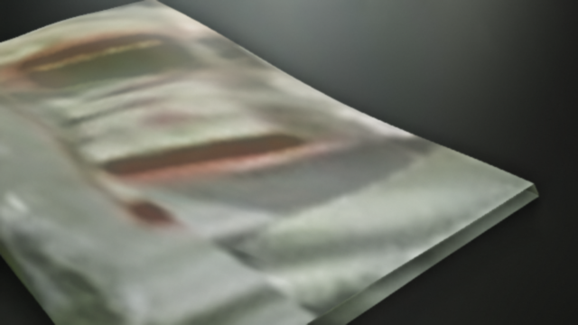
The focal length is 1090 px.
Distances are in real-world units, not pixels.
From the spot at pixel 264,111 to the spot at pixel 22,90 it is 101 mm.
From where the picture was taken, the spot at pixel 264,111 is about 463 mm away.
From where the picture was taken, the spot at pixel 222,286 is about 402 mm away.
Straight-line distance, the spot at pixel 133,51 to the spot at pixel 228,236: 111 mm.
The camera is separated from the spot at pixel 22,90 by 453 mm.
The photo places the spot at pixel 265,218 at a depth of 425 mm.
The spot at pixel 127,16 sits 503 mm from the camera.
